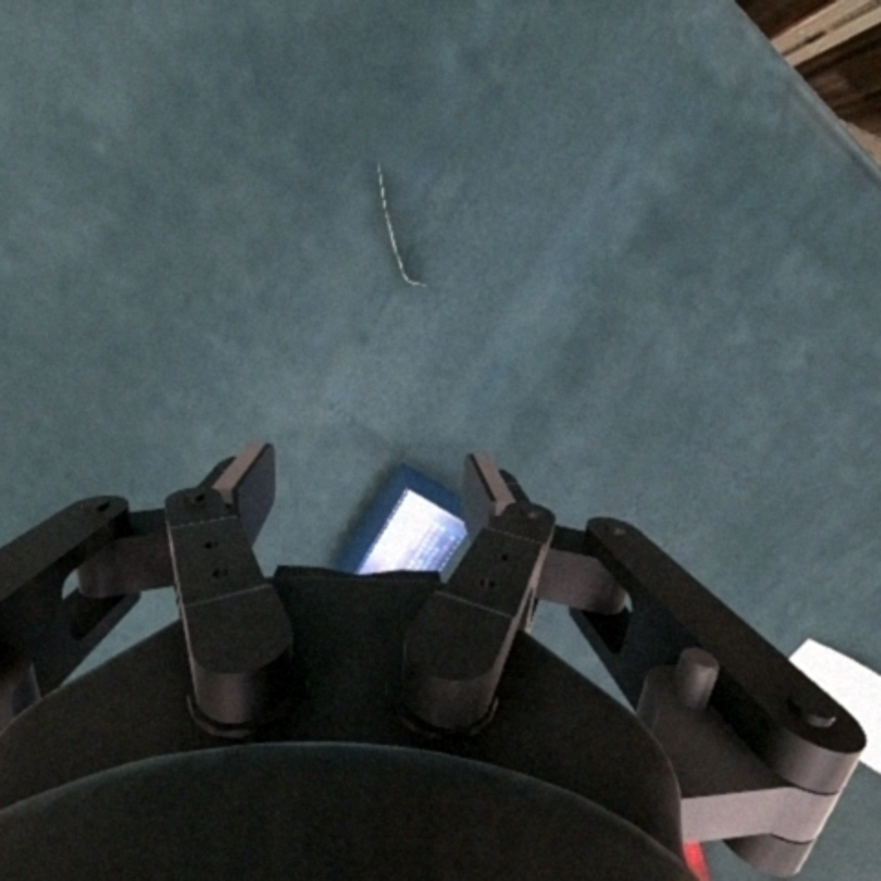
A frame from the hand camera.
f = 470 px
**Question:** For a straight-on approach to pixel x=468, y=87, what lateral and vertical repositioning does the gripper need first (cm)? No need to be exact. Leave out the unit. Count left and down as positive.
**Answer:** (-5, -15)

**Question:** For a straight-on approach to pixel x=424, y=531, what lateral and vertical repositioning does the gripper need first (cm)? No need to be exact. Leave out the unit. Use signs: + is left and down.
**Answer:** (-3, 8)

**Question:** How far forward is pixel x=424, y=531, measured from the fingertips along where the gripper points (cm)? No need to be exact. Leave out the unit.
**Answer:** 10

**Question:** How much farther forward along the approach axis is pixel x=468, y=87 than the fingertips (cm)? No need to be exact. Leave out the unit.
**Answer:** 14

